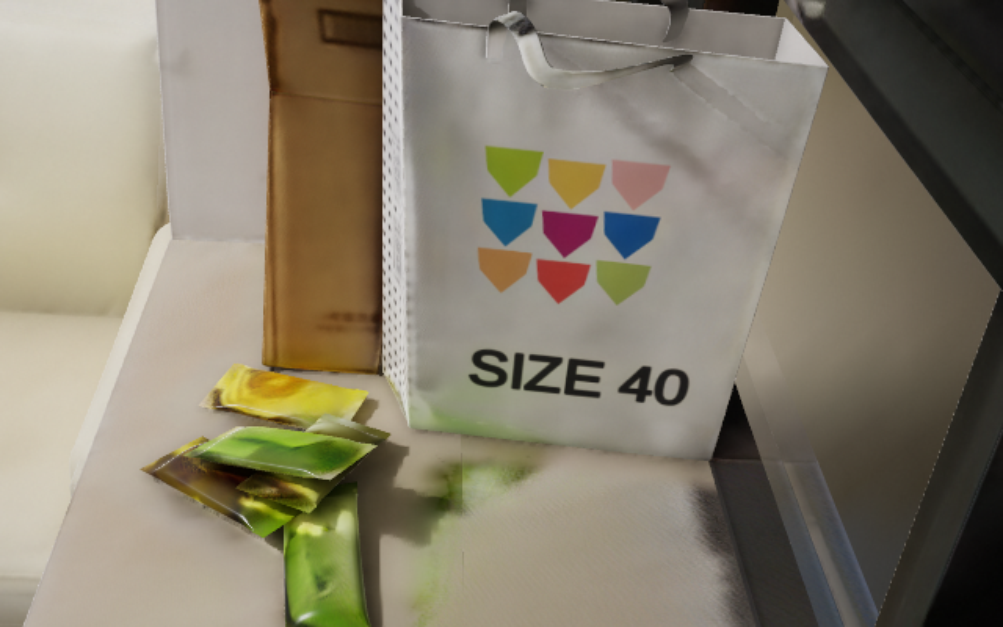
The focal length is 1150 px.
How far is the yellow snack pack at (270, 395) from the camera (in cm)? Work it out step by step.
True size ≈ 13.8 cm
Edges: (216, 384), (354, 414)
Size in the image = sqrt((354 - 216)^2 + (414 - 384)^2) = 141 px
Depth = focal length * true size / size in the image = 1150 * 13.8 / 141 = 112.6 cm
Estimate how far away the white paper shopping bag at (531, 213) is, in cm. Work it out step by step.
True size ≈ 32.4 cm
Edges: (382, 198), (777, 239)
Size in the image = sqrt((777 - 382)^2 + (239 - 198)^2) = 397 px
Depth = focal length * true size / size in the image = 1150 * 32.4 / 397 = 93.9 cm
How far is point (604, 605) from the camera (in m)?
0.902
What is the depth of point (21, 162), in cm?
173.0
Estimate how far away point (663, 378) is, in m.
0.998
